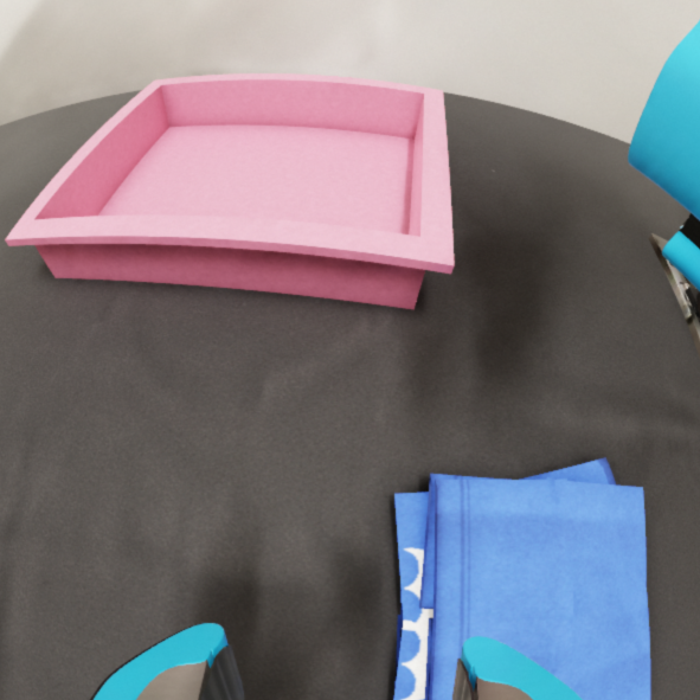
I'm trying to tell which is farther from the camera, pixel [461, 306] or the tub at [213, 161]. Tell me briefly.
That would be the tub at [213, 161].

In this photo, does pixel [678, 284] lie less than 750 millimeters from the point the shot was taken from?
Yep

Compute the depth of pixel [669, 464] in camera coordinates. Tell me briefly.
Looks like 249 millimeters.

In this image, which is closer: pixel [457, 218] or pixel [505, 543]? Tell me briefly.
pixel [505, 543]

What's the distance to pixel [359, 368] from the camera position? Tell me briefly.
282 millimeters from the camera.

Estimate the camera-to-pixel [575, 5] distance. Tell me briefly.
The depth is 383 millimeters.

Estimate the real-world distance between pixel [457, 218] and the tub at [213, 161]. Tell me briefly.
266 millimeters or so.

